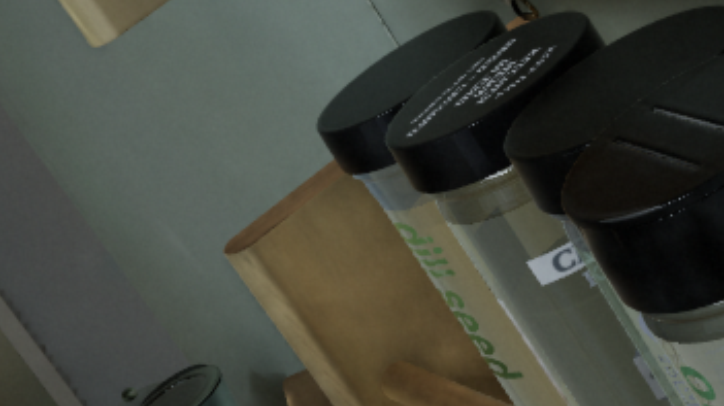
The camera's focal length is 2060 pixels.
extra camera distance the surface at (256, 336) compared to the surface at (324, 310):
678 millimeters
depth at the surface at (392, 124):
439 millimeters
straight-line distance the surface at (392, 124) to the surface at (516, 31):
35 millimeters
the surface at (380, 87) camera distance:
476 millimeters
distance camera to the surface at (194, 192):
1051 millimeters
